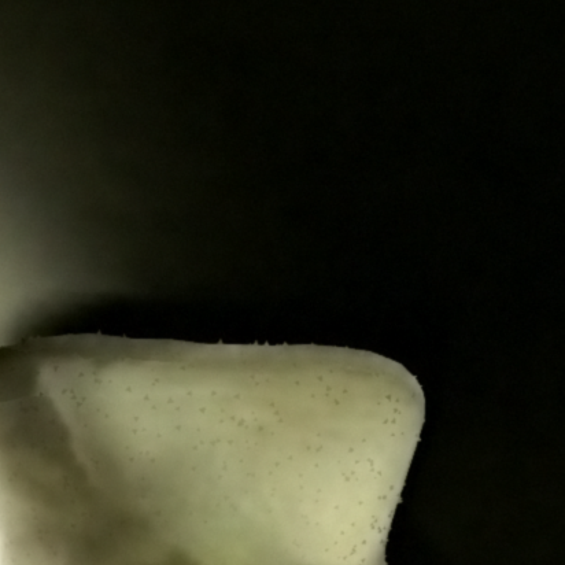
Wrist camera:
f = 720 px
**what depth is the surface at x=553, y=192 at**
11.9 cm

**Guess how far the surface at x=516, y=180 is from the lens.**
11.8 cm

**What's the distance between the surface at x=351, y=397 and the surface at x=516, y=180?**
4.3 cm

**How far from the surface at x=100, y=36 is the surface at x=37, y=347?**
4.7 cm

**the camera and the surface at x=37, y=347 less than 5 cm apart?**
no

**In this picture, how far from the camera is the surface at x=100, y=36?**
10.9 cm

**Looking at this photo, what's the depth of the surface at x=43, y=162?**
11.5 cm

